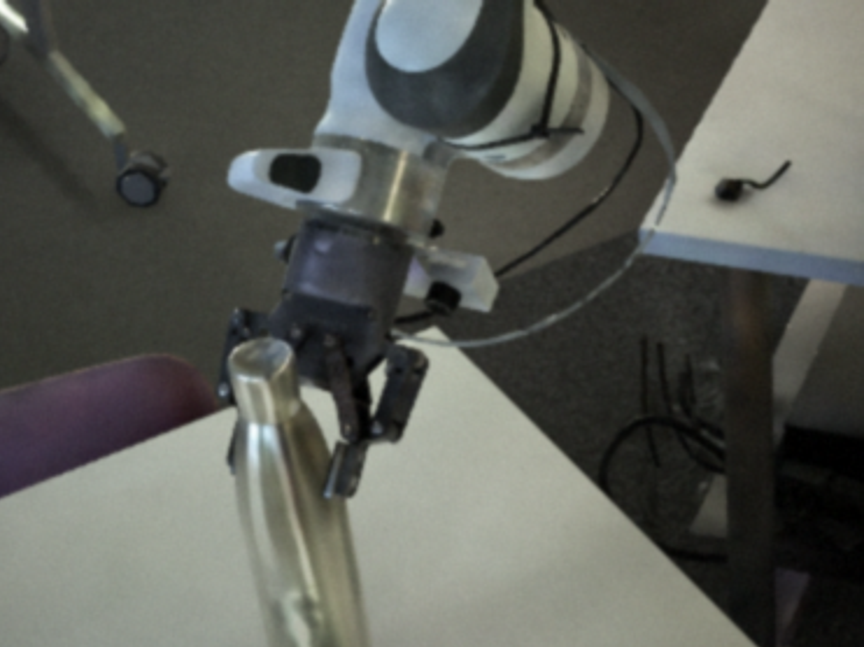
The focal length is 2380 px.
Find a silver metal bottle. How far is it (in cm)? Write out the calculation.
Pixel: (313, 620)
Opposite edges: (247, 552), (351, 531)
Size in pixels = √((351 - 247)² + (552 - 531)²) = 106 px
Physical size ≈ 6.7 cm
Depth = focal length × physical size / size in pixels = 2380 × 6.7 / 106 = 150.4 cm
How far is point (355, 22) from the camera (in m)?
1.502
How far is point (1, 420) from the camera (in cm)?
191.3
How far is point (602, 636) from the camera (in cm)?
160.8
